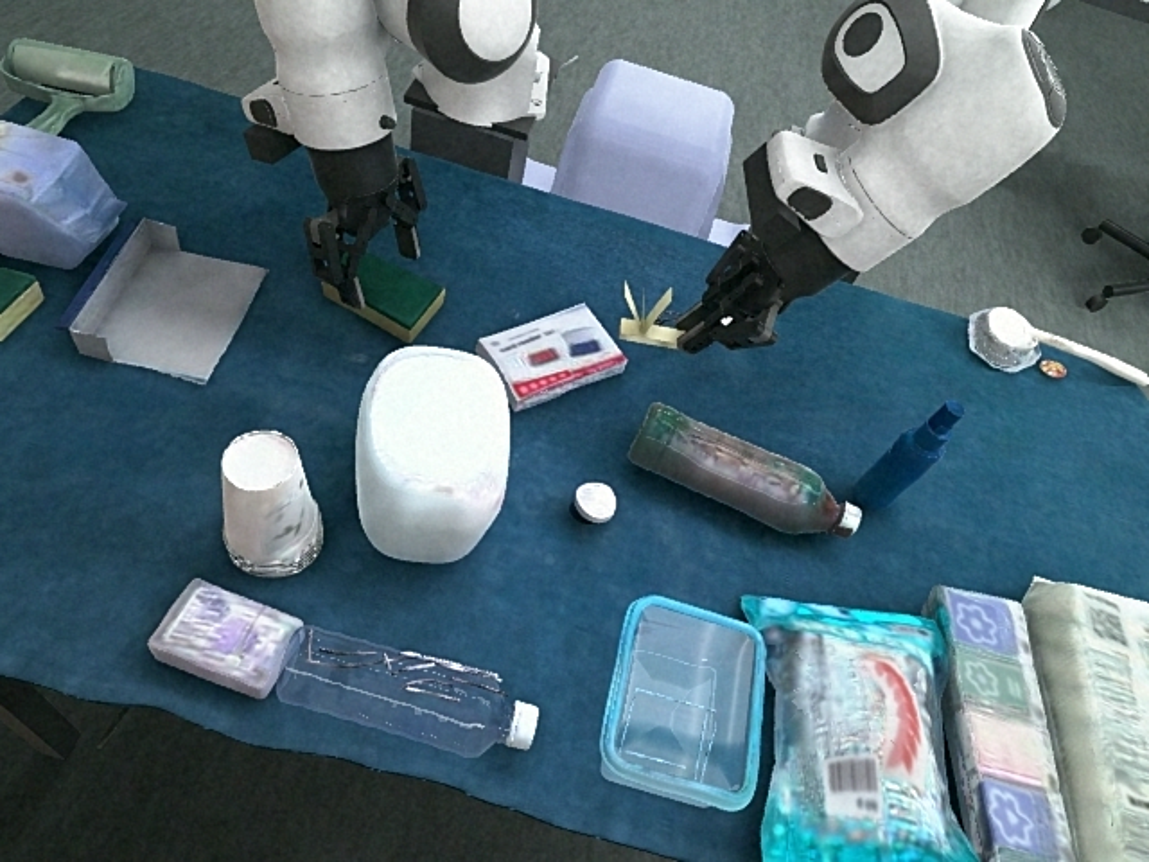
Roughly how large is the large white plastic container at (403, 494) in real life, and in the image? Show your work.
Actual span ≈ 17.4 cm
Opposite edges: (432, 347), (432, 563)
Span in the image = 563 - 347 = 216 px
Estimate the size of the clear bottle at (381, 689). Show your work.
Actual span ≈ 16.7 cm
Opposite edges: (281, 663), (511, 723)
Span in the image = √((511 - 281)² + (723 - 663)²) = 238 px
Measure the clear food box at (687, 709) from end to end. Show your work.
Actual span ≈ 14.4 cm
Opposite edges: (670, 798), (708, 610)
Span in the image = √((708 - 670)² + (798 - 610)²) = 192 px
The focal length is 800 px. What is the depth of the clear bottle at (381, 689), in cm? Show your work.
Distance from the camera = focal length · actual span / span in the image = 800 · 16.7 / 238 = 56.1 cm
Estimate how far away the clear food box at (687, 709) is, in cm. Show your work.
Distance from the camera = focal length · actual span / span in the image = 800 · 14.4 / 192 = 60.0 cm
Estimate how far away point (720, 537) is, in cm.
75.2
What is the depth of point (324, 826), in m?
1.210
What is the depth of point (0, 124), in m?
0.734
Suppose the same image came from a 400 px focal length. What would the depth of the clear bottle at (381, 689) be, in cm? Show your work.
Distance from the camera = focal length · actual span / span in the image = 400 · 16.7 / 238 = 28.1 cm
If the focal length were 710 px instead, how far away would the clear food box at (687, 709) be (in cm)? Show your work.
Distance from the camera = focal length · actual span / span in the image = 710 · 14.4 / 192 = 53.2 cm
